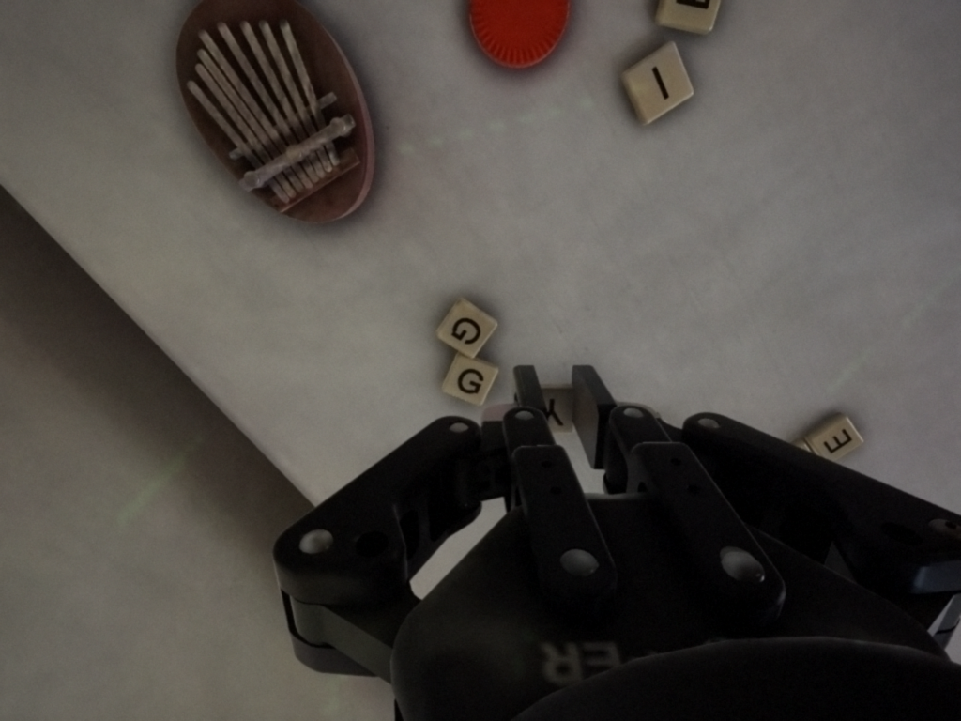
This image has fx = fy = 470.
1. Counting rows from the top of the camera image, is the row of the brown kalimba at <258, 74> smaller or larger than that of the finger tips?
The row number is smaller for the brown kalimba at <258, 74>.
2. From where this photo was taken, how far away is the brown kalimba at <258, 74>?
I'd say 147 mm.
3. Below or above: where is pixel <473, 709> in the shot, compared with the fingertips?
Pixel <473, 709> appears below the fingertips in the shot.
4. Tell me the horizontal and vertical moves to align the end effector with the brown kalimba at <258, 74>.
The move is 95 mm left and 104 mm up.
